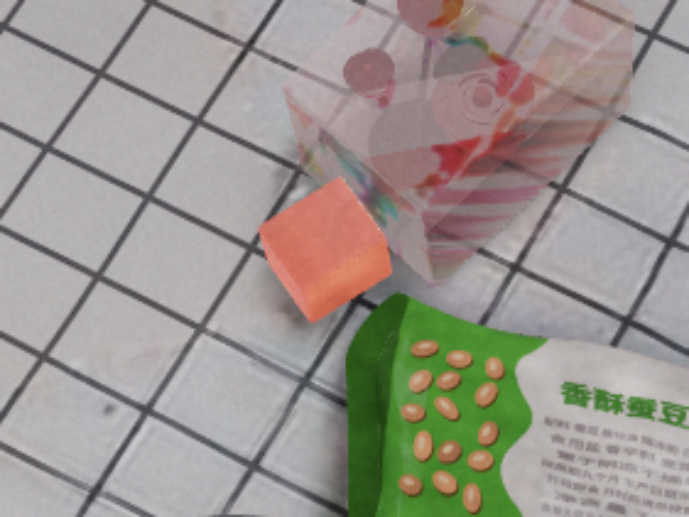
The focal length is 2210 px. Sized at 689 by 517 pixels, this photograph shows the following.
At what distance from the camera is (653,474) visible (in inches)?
30.73

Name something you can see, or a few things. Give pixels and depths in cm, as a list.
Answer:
- orange block (351, 256): 81.9 cm

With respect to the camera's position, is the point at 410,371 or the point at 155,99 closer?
the point at 410,371

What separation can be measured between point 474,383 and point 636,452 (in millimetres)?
64

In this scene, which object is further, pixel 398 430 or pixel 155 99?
pixel 155 99

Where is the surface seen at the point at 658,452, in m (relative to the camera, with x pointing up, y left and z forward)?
(-0.069, -0.112, 0.784)

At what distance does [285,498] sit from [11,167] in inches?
7.12

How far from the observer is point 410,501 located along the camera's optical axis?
79.5cm

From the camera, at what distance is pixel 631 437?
2.582ft

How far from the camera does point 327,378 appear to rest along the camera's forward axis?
32.86 inches

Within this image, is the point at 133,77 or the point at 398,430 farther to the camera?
the point at 133,77

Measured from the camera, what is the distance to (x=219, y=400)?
2.740 ft

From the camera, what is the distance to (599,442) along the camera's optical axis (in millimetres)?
787

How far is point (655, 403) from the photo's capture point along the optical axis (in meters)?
0.794

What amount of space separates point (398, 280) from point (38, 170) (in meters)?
0.154

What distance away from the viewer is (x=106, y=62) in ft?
2.953

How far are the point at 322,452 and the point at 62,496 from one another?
99 millimetres

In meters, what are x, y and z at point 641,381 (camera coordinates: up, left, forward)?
(-0.044, -0.108, 0.800)
